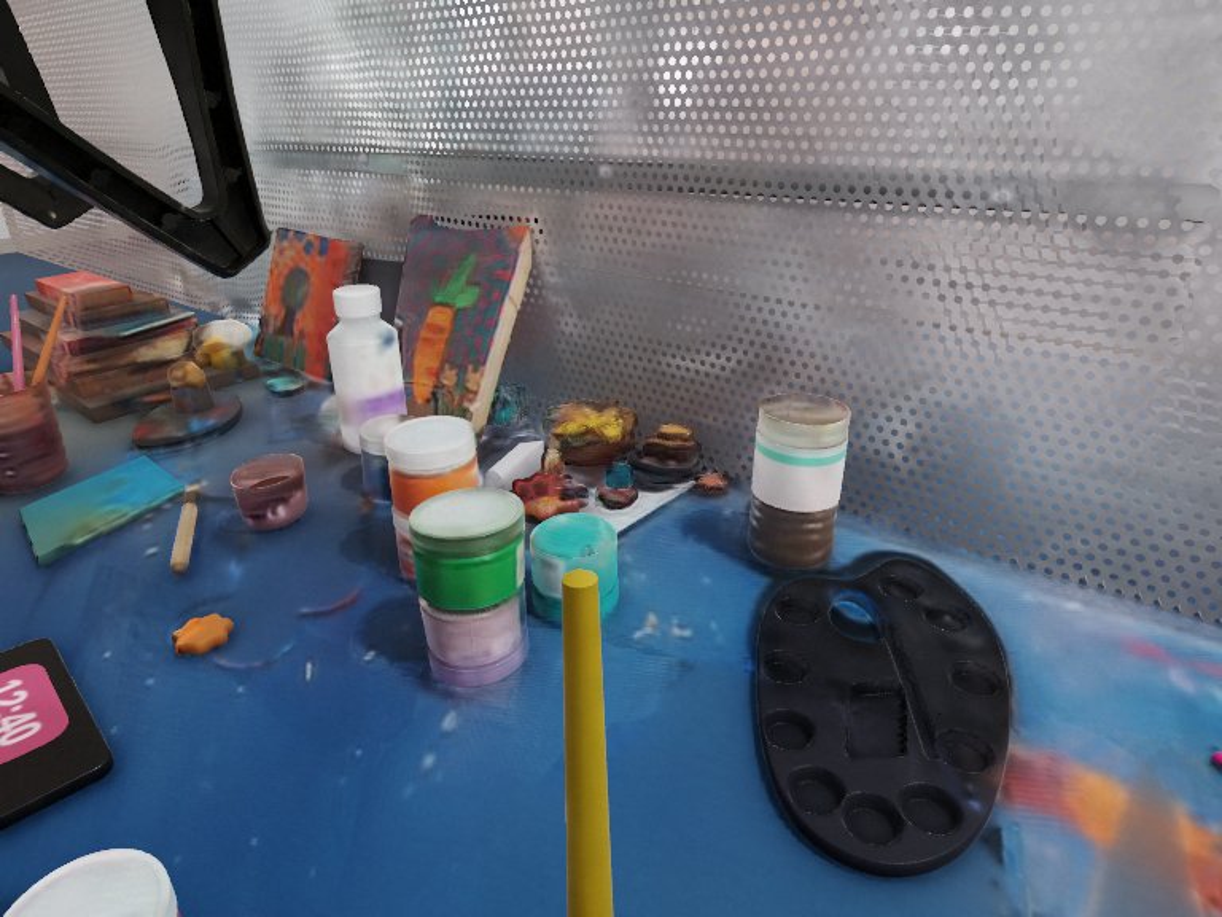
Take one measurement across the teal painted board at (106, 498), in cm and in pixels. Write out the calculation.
True size ≈ 12.4 cm
Edge pixels: (28, 538), (165, 470)
Size in the image = sqrt((165 - 28)^2 + (538 - 470)^2) = 153 px
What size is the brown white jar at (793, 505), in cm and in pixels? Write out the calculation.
True size ≈ 13.0 cm
Edge pixels: (787, 569), (806, 393)
Size in the image = sqrt((806 - 787)^2 + (569 - 393)^2) = 177 px
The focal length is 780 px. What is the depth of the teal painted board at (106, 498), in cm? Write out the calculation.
Depth = focal length * true size / size in the image = 780 * 12.4 / 153 = 63.2 cm
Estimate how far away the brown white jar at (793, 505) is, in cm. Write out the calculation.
Depth = focal length * true size / size in the image = 780 * 13.0 / 177 = 57.3 cm
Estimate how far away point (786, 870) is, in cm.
35.2
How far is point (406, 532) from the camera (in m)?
0.544
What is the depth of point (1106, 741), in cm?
41.7
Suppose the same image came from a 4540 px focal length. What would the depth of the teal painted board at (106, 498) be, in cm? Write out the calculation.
Depth = focal length * true size / size in the image = 4540 * 12.4 / 153 = 367.9 cm
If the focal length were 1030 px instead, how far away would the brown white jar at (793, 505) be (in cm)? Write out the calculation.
Depth = focal length * true size / size in the image = 1030 * 13.0 / 177 = 75.6 cm
